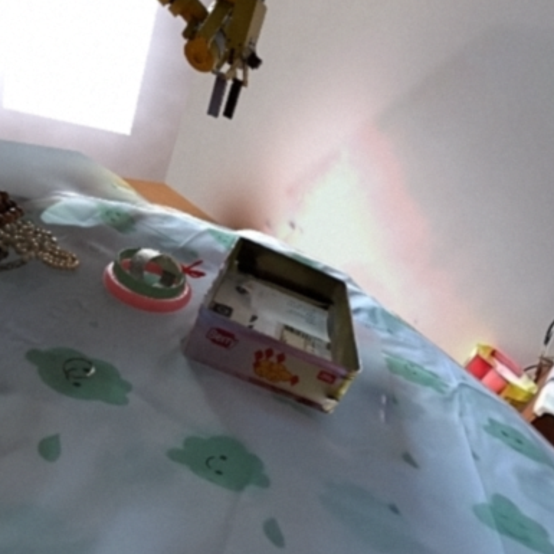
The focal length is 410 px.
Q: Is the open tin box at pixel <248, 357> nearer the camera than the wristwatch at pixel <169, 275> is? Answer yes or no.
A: yes
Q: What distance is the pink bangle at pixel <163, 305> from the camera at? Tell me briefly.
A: I'd say 36.5 cm.
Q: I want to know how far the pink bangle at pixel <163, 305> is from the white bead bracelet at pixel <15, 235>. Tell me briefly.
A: About 13.3 cm.
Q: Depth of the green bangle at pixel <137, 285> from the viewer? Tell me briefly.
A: Approximately 36.0 cm.
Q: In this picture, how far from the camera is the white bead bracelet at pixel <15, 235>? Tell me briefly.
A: The camera is 33.7 cm from the white bead bracelet at pixel <15, 235>.
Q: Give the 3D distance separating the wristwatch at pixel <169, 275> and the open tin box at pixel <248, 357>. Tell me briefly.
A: Looks like 13.5 cm.
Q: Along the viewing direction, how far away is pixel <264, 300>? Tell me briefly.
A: The depth is 48.3 cm.
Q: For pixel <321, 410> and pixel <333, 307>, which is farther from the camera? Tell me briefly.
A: Pixel <333, 307> is further away.
